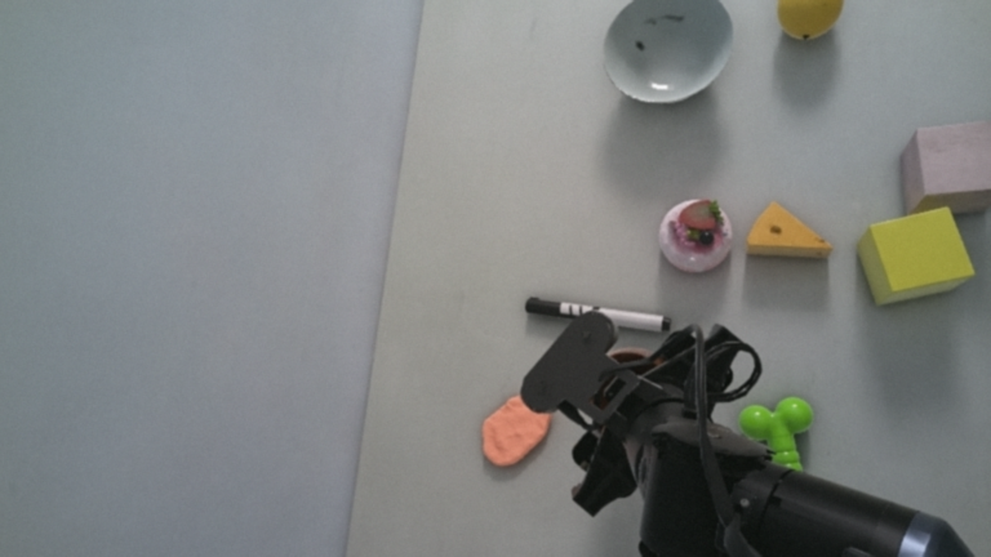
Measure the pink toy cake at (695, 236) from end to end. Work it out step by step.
Real span ≈ 7.0 cm
Opposite edges: (695, 200), (695, 272)
Span in pixels = 272 - 200 = 72 px
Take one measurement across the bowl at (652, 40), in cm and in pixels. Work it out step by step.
Real span ≈ 12.6 cm
Opposite edges: (602, 51), (731, 51)
Span in pixels = 731 - 602 = 129 px
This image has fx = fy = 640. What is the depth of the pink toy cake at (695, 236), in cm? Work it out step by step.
Distance = focal length × real span / span in pixels = 640 × 7.0 / 72 = 62.2 cm
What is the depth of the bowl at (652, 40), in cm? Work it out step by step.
Distance = focal length × real span / span in pixels = 640 × 12.6 / 129 = 62.5 cm
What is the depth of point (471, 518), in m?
0.658
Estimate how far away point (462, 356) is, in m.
0.700
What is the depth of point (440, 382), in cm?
70.2
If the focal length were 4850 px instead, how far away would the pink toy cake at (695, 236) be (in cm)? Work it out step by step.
Distance = focal length × real span / span in pixels = 4850 × 7.0 / 72 = 471.5 cm
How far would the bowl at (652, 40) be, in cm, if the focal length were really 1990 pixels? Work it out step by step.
Distance = focal length × real span / span in pixels = 1990 × 12.6 / 129 = 194.4 cm
